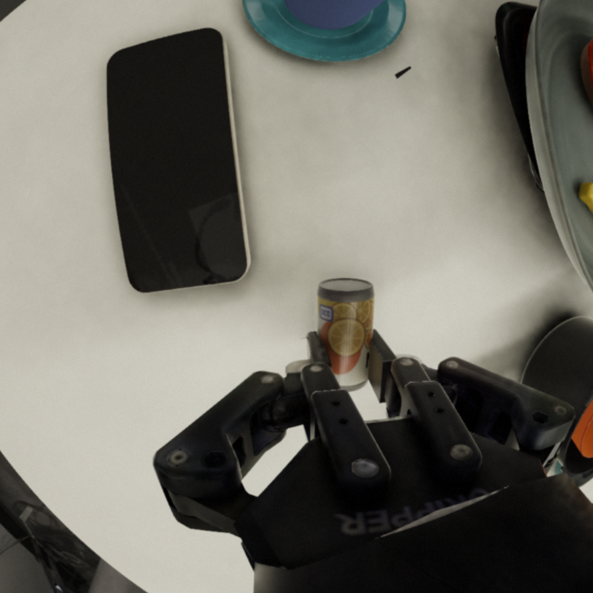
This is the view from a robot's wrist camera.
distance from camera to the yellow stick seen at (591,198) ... 14.0cm
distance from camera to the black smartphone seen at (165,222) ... 16.3cm
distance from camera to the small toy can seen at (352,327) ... 14.5cm
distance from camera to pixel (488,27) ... 15.0cm
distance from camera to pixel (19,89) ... 14.1cm
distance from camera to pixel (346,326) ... 14.4cm
